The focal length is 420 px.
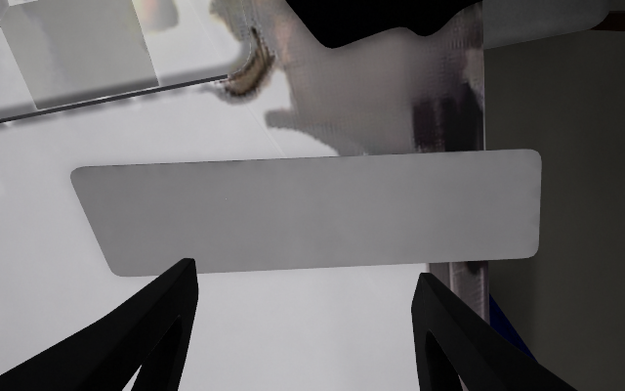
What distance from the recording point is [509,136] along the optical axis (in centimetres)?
103.5

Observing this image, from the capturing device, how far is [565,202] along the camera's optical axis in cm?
111.4

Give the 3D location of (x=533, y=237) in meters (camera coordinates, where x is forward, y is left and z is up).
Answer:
(0.276, -0.146, -0.027)

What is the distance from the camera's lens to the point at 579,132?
3.407 feet

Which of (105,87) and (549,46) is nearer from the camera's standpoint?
(105,87)

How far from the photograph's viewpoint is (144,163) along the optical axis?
0.815ft

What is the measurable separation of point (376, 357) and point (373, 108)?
187 mm

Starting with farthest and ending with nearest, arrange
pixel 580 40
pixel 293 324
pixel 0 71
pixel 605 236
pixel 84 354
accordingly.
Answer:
1. pixel 605 236
2. pixel 580 40
3. pixel 293 324
4. pixel 0 71
5. pixel 84 354

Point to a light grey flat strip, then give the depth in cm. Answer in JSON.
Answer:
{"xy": [428, 227], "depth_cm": 27.0}

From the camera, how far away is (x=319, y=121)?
243 millimetres

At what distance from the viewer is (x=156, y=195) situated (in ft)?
0.833

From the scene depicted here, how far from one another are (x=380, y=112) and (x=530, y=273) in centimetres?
115.3

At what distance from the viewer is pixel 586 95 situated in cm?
100.3

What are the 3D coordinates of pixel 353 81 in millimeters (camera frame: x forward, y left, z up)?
(235, -23, 64)

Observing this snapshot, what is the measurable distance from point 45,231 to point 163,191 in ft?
0.270

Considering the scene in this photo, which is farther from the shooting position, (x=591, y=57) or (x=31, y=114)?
(x=591, y=57)

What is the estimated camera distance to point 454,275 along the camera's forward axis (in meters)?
0.288

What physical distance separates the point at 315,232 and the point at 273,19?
0.127 meters
